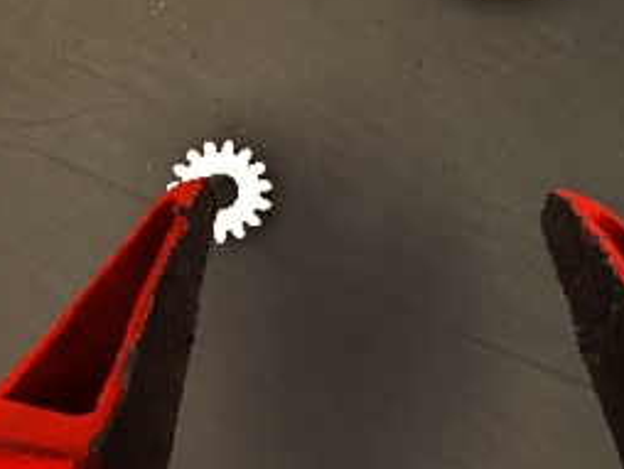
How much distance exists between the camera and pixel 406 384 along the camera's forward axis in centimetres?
23.2

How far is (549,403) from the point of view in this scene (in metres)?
0.236

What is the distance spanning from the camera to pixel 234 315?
227mm

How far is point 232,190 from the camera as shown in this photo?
0.224m

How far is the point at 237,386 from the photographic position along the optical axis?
0.229 metres

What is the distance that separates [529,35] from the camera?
0.740 feet

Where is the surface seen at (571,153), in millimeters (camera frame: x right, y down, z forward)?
(125, -41, 230)

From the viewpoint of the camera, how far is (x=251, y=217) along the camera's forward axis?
0.200 m

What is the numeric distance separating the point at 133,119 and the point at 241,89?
0.167 ft

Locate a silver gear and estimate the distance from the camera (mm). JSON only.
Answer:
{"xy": [224, 229], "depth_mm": 199}

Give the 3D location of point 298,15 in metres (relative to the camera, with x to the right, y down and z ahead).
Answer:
(-0.007, -0.105, 0.220)

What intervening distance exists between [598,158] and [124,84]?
8.97 inches

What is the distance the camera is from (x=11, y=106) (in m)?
0.217

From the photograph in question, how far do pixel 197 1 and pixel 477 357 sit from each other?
21.1 centimetres
